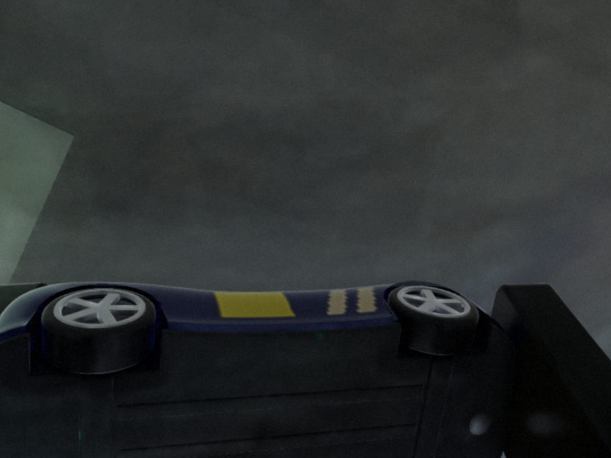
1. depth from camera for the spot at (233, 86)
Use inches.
4 in.
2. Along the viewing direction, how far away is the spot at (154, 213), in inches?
4 in.
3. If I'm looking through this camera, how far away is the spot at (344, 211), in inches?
4 in.
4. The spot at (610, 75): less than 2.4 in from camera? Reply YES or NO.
NO.
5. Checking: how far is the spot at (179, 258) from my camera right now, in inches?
5 in.
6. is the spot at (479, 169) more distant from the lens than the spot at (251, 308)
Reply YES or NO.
YES.
